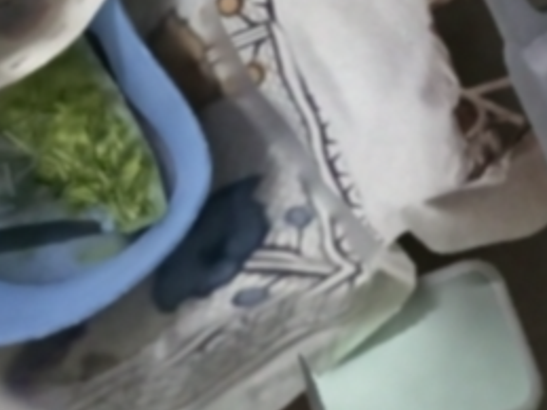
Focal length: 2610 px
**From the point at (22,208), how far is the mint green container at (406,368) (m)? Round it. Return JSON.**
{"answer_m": 0.3}

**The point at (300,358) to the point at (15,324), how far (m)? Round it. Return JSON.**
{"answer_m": 0.2}

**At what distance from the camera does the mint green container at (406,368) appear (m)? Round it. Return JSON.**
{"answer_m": 2.0}

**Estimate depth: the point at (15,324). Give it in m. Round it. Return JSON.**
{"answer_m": 2.0}

